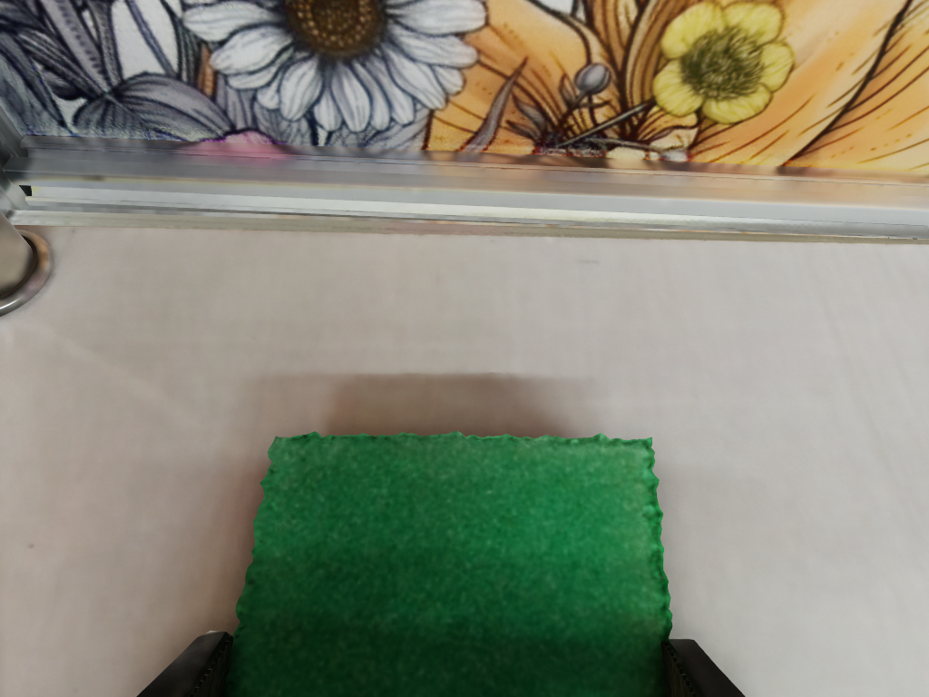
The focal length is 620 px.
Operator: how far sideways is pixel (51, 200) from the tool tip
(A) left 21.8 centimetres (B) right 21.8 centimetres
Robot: (A) left 21.8 centimetres
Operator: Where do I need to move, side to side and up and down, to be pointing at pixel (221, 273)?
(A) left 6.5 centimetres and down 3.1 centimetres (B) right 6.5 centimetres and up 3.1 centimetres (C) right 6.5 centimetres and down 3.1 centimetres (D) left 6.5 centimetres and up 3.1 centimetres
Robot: (D) left 6.5 centimetres and up 3.1 centimetres
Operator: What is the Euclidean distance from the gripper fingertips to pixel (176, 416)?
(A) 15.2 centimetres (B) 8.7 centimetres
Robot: (B) 8.7 centimetres
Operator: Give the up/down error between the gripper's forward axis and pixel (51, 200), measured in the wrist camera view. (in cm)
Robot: up 1.4 centimetres
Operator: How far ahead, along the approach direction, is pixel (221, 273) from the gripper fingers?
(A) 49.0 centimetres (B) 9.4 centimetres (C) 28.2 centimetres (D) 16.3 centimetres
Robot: (B) 9.4 centimetres
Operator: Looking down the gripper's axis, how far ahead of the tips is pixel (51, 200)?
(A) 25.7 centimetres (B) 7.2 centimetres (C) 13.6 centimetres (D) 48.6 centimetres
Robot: (A) 25.7 centimetres
